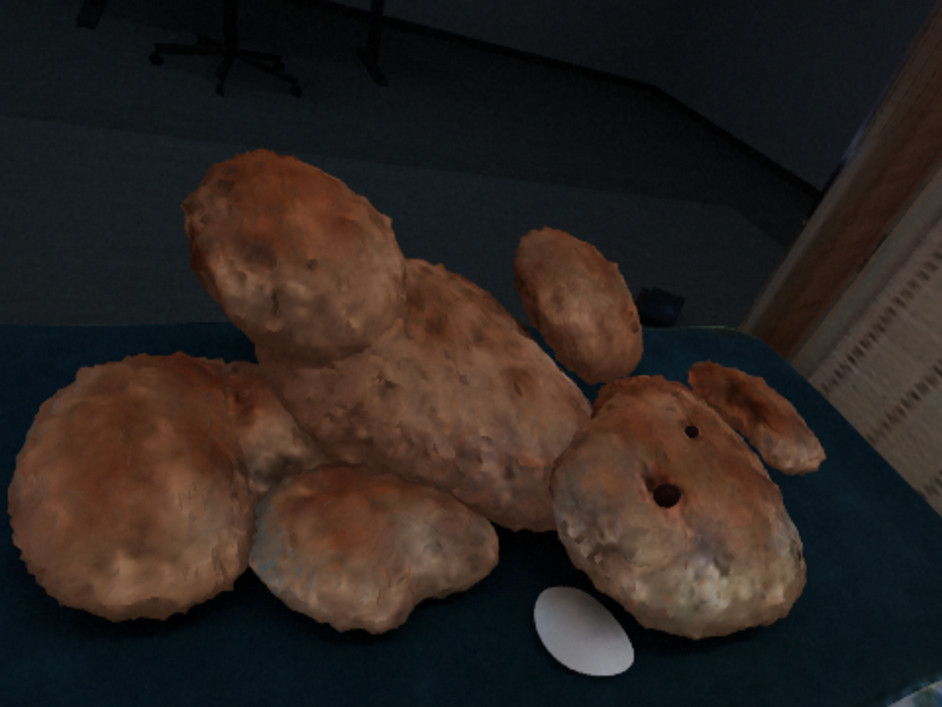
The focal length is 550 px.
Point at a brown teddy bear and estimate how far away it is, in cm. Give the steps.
Pixel: (330, 448)
Edges: (76, 380), (798, 413)
Span in pixels = √((798 − 76)² + (413 − 380)²) = 723 px
Physical span ≈ 35.4 cm
Depth = focal length × physical span ÷ span in pixels = 550 × 35.4 ÷ 723 = 26.9 cm
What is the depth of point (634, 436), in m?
0.260
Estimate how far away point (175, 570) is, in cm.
21.3
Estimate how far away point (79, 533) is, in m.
0.203
